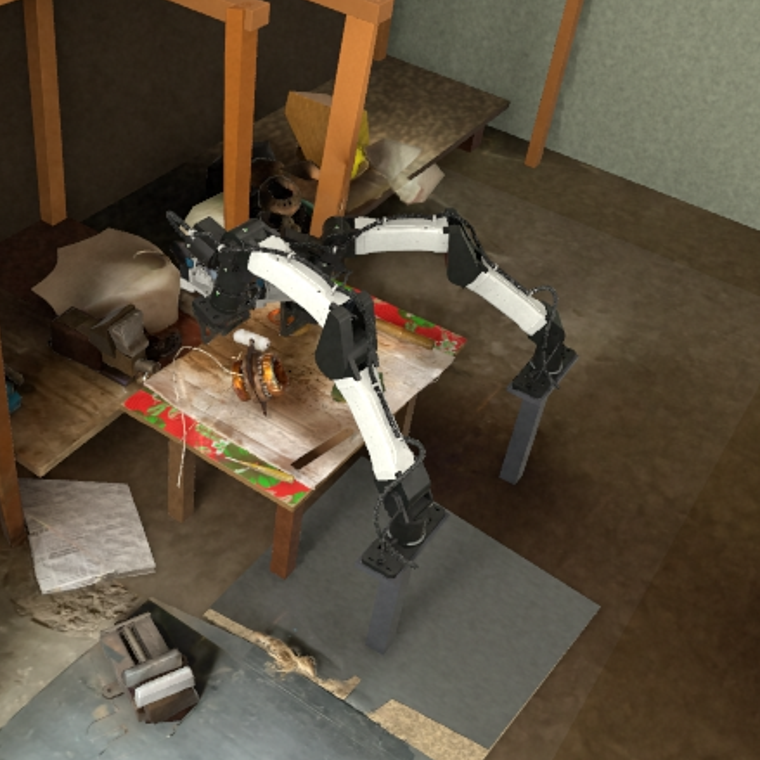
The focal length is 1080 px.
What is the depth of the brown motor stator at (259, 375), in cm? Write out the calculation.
Physical span ≈ 11.5 cm
Opposite edges: (241, 401), (275, 353)
Apparent span = √((275 − 241)² + (401 − 353)²) = 59 px
Distance = focal length × physical span / apparent span = 1080 × 11.5 / 59 = 210.5 cm
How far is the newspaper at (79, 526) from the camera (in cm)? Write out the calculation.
Physical span ≈ 22.9 cm
Opposite edges: (29, 537), (138, 515)
Apparent span = √((138 − 29)² + (537 − 515)²) = 111 px
Distance = focal length × physical span / apparent span = 1080 × 22.9 / 111 = 222.8 cm
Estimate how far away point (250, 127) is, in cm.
222.3
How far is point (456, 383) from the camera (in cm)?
280.4
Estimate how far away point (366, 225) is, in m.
2.056
